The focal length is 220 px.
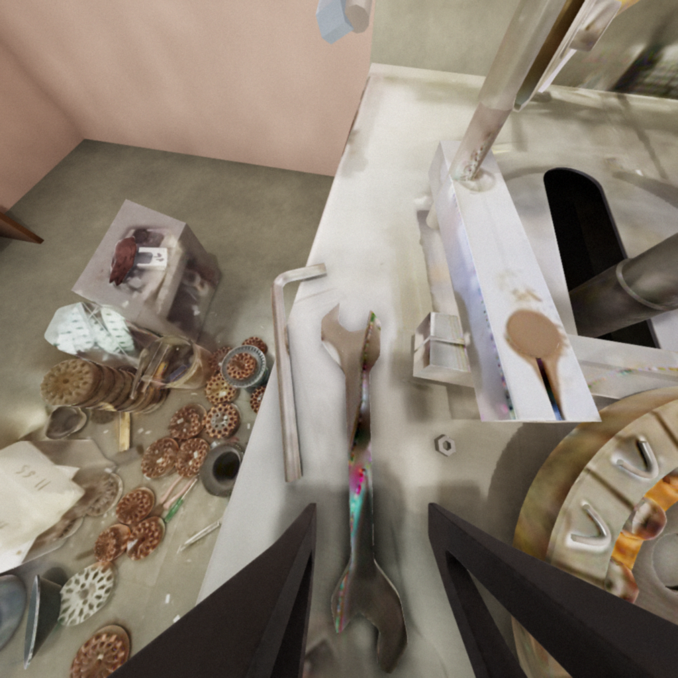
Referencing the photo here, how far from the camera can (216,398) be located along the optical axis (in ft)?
2.908

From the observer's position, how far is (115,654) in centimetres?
61.9

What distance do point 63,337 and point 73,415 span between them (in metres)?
0.373

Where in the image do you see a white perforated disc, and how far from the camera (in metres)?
[93, 583], 0.664 metres

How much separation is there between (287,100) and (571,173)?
1.419 meters

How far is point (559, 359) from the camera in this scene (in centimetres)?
8.1

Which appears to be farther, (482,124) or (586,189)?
(586,189)

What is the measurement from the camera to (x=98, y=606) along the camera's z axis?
650 mm

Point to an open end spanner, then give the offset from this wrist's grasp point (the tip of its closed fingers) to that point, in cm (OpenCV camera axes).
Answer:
(362, 581), offset (-0.4, 2.8, 0.2)

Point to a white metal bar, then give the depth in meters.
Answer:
(483, 251), 0.099 meters

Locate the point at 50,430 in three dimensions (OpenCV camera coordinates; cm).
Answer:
(-106.5, 33.6, 81.6)

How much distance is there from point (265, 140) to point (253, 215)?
1.551ft

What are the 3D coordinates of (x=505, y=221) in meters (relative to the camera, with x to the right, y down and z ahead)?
(0.080, -0.057, 0.107)

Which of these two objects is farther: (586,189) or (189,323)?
(189,323)

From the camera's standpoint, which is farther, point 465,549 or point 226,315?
point 226,315

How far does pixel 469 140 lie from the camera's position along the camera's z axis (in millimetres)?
103

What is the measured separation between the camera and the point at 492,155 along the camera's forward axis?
0.126 m

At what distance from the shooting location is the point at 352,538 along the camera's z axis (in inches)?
3.84

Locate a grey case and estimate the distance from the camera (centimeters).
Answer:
(137, 280), 76.5 centimeters

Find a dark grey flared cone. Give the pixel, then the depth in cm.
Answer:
(44, 595), 62.0 cm

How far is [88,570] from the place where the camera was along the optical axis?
675mm

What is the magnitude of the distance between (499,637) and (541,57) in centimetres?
17.1
